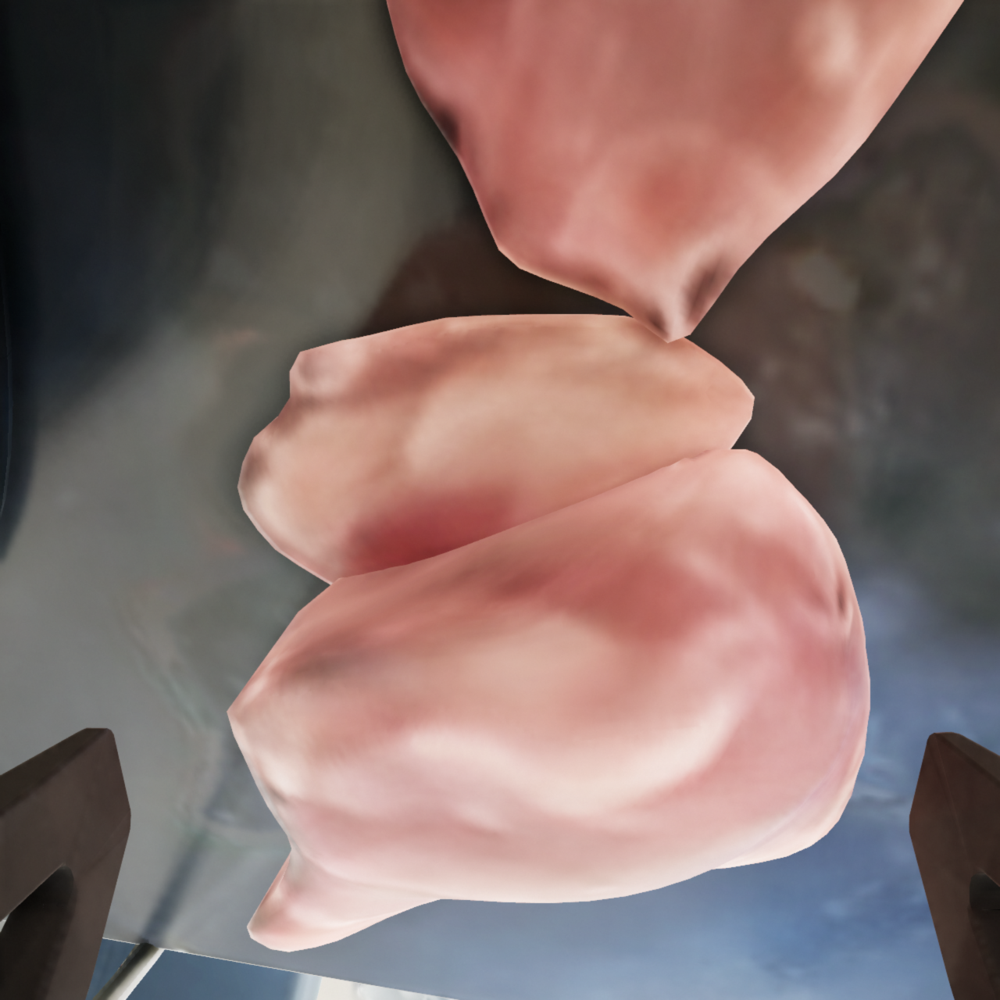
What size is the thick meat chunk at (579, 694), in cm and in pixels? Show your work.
Real size ~ 6.0 cm
Edges: (253, 777), (863, 623)
Size in pixels = sqrt((863 - 253)**2 + (777 - 623)**2) = 629 px
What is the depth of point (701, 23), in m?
0.083
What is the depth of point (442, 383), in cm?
10.6
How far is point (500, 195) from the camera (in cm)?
10.2
